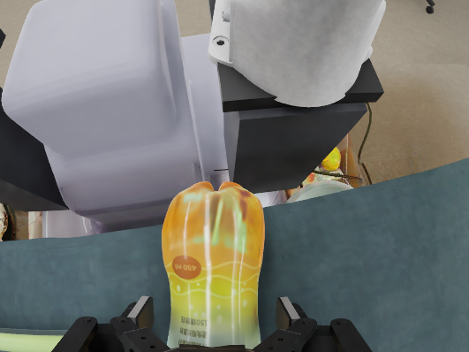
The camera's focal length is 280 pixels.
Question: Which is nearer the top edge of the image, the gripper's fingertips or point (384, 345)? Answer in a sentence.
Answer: The gripper's fingertips are nearer the top of the image than point (384, 345).

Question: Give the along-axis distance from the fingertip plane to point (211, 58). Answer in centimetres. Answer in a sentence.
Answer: In the gripper's forward direction, the gap from the tips to point (211, 58) measures 7.2 cm.

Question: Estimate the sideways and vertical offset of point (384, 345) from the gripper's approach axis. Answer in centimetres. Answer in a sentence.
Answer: To line the gripper up with point (384, 345) in its own frame, it should move 15.4 cm to the right and 6.5 cm down.

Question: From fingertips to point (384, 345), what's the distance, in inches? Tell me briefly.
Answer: Straight-line range from the fingertips to point (384, 345): 6.6 in.

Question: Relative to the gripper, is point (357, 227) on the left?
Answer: No

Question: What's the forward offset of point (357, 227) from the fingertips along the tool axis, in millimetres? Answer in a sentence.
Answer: The along-axis distance from the fingertips to point (357, 227) works out to 44 mm.

